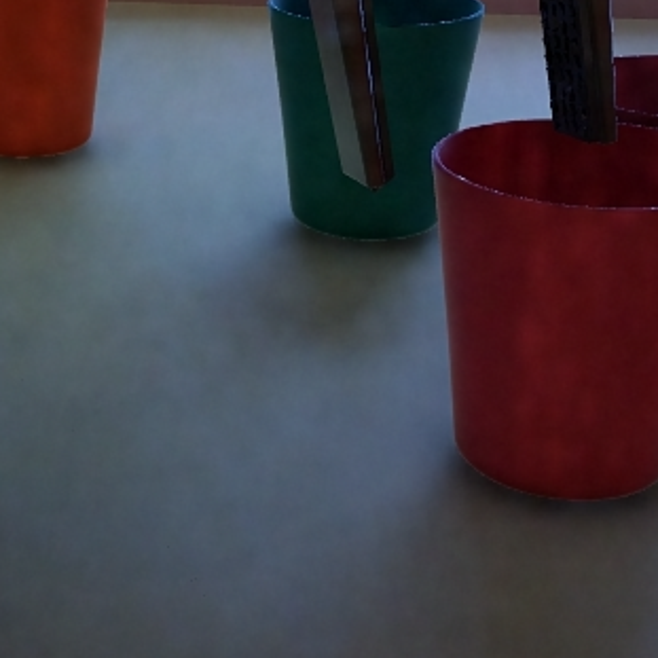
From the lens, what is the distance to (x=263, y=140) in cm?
69.0

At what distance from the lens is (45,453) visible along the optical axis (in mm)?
419

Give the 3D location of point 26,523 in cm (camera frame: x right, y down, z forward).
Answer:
(-7.2, 4.6, 38.5)

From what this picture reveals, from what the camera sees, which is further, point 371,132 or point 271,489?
point 271,489

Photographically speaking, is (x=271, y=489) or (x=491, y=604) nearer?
(x=491, y=604)

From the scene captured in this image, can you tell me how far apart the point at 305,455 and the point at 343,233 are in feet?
0.541

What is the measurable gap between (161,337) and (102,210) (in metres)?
0.121

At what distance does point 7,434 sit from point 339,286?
14.6cm

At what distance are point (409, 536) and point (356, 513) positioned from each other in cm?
1.6

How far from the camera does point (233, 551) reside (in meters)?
0.378

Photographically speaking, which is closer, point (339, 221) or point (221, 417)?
point (221, 417)

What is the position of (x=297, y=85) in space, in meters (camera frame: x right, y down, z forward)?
(-0.011, -0.084, 0.558)

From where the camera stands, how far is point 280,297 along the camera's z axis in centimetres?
52.5

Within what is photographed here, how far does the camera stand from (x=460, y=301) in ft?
1.305

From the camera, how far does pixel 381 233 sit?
1.880 feet

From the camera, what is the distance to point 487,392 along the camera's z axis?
15.76 inches

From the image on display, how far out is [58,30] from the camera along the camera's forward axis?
63.0 cm
